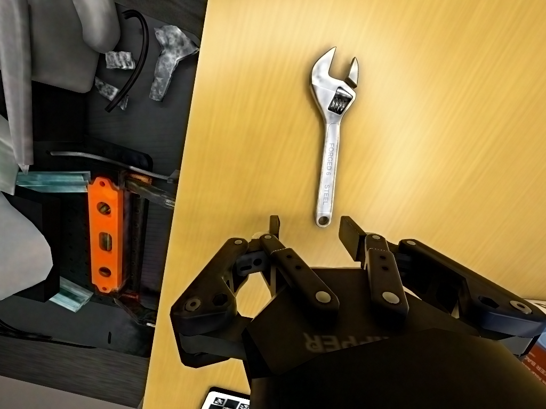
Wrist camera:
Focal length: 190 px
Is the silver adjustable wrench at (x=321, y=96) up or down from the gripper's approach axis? You'd move up.
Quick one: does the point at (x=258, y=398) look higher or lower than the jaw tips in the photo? In the photo, the point at (x=258, y=398) appears lower than the jaw tips.
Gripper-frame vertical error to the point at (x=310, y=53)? For the arm to point straight at the point at (x=310, y=53), its up/down shift in the gripper's own frame is 13.6cm up.
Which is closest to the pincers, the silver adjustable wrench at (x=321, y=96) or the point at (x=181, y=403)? The closer one is the silver adjustable wrench.
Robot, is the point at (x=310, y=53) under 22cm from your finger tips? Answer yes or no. Yes.
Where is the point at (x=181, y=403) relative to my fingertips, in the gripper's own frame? Move 17.8cm to the left, 32.9cm down and 2.1cm forward.
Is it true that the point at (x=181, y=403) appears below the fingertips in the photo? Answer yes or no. Yes.
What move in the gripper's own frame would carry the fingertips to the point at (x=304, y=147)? 0.3cm to the left, 6.5cm up and 2.5cm forward.
